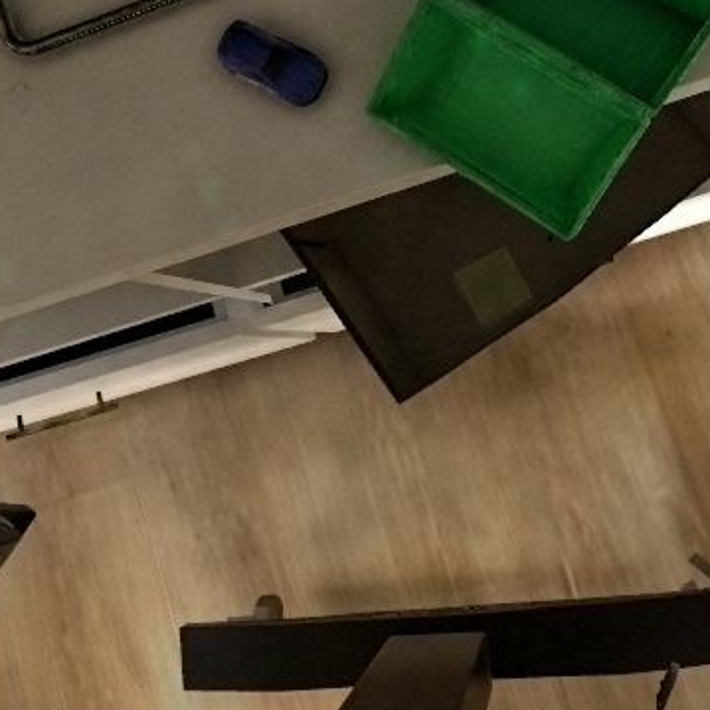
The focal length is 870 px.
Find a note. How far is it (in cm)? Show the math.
Pixel: (485, 279)
Edges: (479, 259), (506, 310)
Span in the image = sqrt((506 - 479)**2 + (310 - 259)**2) = 58 px
Real span ~ 4.6 cm
Distance = focal length * real span / span in the image = 870 * 4.6 / 58 = 69.0 cm
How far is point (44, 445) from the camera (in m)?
1.197
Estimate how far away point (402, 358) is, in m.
0.706
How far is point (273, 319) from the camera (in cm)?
77.0
